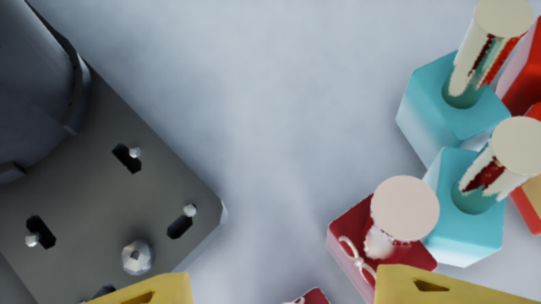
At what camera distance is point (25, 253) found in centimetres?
17.4

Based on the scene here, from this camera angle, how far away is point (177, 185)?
180 mm

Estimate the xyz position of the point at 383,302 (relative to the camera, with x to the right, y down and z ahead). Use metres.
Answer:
(0.020, 0.027, 0.086)

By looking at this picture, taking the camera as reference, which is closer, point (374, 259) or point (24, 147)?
point (374, 259)

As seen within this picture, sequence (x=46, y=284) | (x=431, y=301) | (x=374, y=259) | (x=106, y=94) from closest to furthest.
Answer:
(x=431, y=301) < (x=374, y=259) < (x=46, y=284) < (x=106, y=94)

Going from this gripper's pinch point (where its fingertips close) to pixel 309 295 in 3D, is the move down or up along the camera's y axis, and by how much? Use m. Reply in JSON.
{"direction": "down", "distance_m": 0.019}

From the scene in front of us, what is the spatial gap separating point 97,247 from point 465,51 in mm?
137

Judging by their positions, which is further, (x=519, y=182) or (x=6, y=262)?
(x=6, y=262)

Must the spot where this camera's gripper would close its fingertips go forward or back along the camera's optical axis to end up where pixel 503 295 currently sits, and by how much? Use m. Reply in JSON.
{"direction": "back", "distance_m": 0.019}

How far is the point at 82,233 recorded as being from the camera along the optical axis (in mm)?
176

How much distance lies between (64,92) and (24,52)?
2.7 centimetres

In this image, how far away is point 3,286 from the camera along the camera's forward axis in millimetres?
179

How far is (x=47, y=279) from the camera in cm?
17.0

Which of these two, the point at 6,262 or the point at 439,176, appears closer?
the point at 439,176

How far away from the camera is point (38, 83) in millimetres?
168

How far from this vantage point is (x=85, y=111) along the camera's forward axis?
19.3cm

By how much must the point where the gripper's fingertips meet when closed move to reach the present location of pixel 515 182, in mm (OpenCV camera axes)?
(56, -18, 26)

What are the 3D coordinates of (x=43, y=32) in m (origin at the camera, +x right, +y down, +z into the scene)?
(-0.081, -0.043, 0.174)

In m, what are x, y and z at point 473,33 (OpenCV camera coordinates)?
(0.055, -0.032, 0.132)

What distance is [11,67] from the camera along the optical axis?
6.07 inches

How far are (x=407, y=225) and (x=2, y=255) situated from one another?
152 mm

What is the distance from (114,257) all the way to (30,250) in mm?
32

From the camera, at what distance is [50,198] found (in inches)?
7.16

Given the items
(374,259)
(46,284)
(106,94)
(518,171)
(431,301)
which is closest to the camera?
(431,301)

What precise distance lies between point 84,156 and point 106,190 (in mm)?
17

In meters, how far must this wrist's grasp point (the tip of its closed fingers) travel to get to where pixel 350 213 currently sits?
0.071
